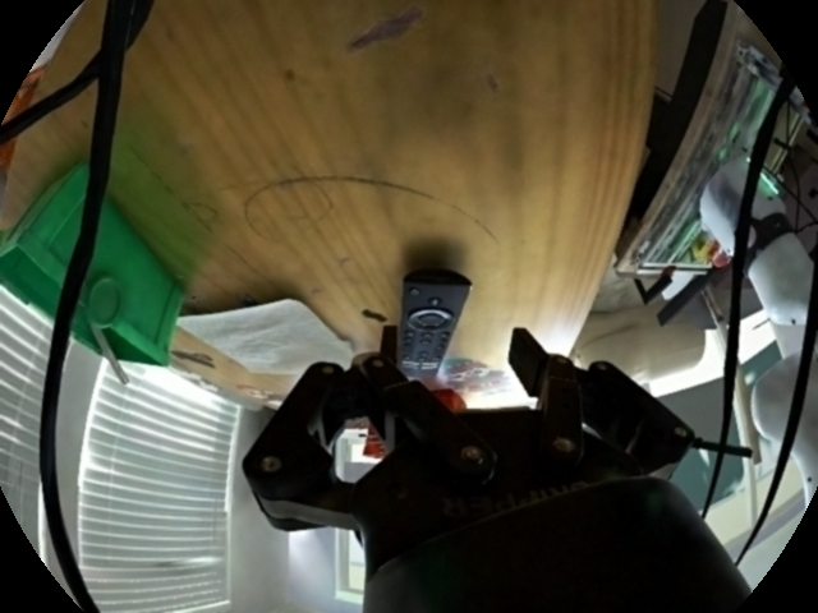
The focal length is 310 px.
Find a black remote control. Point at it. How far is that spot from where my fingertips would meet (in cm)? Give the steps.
Where the fingertips would meet: pixel (453, 338), depth ~ 16.8 cm
Black remote control: pixel (421, 323), depth ~ 19.7 cm
Ahead = object depth - fingertip depth = 19.7 - 16.8 = 2.9 cm
Right of the fingertips ~ -1.7 cm
Down from the fingertips ~ -0.7 cm
Total distance = sqrt(ahead**2 + right**2 + down**2) = sqrt(2.9**2 + (-1.7)**2 + (-0.7)**2) = 3.4 cm
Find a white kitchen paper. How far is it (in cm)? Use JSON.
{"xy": [249, 337], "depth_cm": 25.5}
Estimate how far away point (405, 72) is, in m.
0.08
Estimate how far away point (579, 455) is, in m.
0.06
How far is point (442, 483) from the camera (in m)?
0.07
